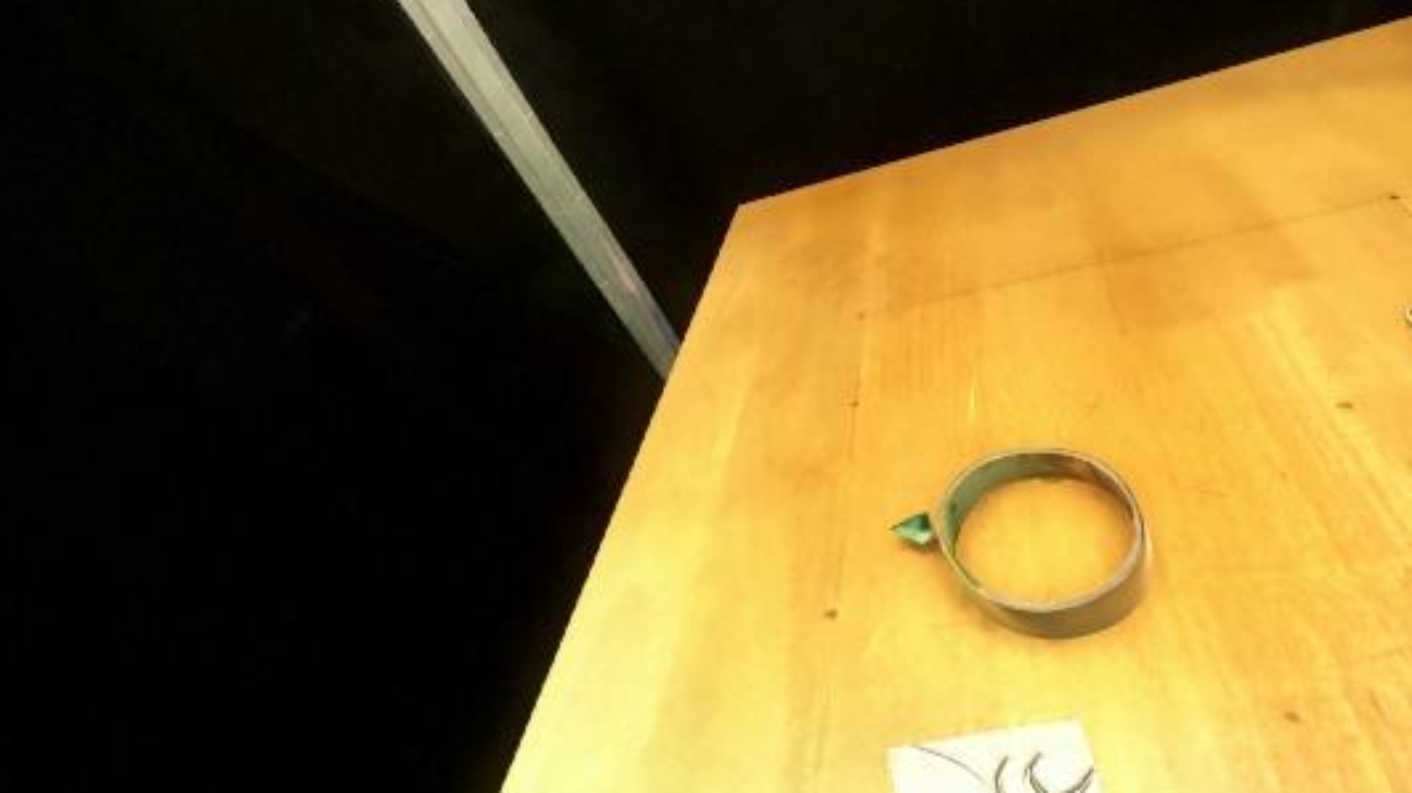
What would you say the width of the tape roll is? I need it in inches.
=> approximately 3.1 in
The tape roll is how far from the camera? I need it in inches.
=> approximately 9.5 in
